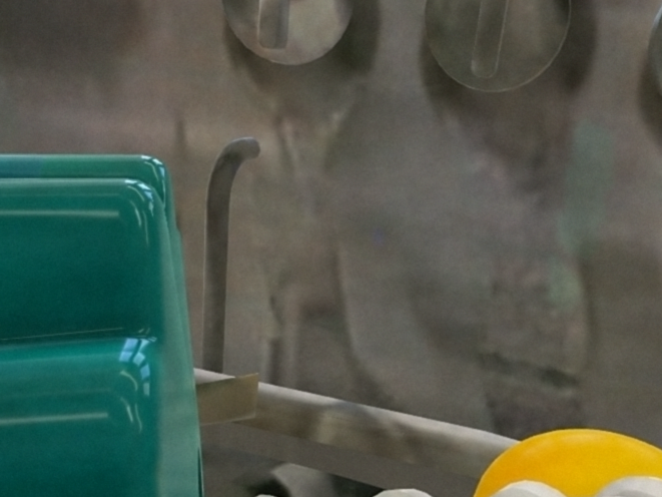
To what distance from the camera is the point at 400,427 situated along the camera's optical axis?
0.218m

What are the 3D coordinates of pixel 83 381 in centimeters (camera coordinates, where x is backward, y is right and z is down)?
(-5.4, -1.9, 1.1)

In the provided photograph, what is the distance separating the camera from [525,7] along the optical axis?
0.735 ft

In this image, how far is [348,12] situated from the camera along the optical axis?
0.248 metres

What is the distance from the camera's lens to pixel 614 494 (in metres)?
0.109

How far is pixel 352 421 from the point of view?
0.221 metres

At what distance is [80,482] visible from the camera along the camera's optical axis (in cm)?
5.0

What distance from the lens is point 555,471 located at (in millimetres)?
137

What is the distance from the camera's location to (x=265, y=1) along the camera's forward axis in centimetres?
24.1

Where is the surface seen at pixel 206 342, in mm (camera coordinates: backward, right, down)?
(-268, -48, 38)

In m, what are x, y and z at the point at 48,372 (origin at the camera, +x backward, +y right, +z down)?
(-0.055, -0.023, 0.010)

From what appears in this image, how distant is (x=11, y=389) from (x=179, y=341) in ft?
0.090

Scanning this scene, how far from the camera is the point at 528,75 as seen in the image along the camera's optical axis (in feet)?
0.753

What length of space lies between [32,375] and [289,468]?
6.84 inches
